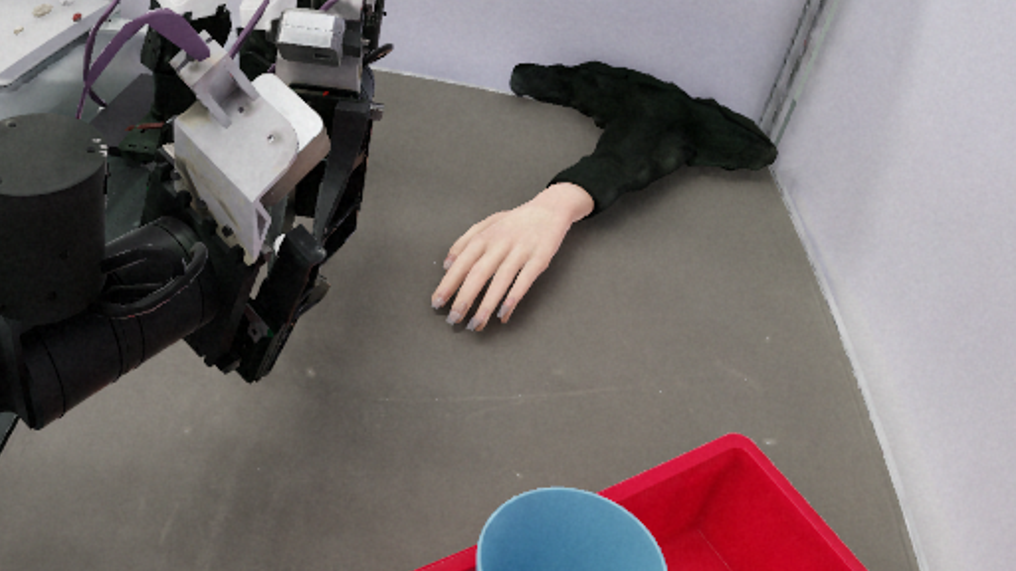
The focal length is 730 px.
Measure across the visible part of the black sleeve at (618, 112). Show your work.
Physical size ≈ 36.1 cm
Opposite edges: (513, 70), (760, 169)
Size in pixels = √((760 - 513)² + (169 - 70)²) = 266 px
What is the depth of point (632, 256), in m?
0.754
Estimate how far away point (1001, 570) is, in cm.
49.1
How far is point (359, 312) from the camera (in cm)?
59.9
